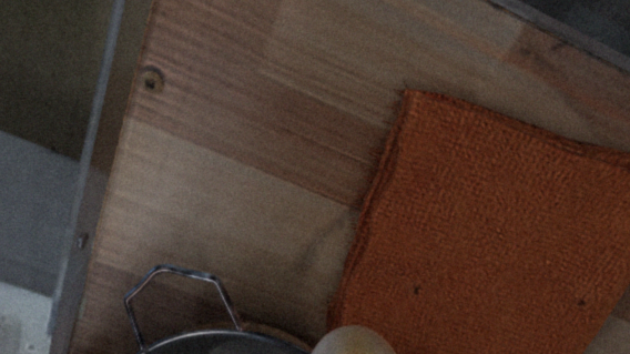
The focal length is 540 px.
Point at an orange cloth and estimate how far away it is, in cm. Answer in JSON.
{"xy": [521, 218], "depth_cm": 18.8}
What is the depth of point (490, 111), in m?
0.173
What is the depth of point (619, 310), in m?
0.214
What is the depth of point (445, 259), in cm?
19.6
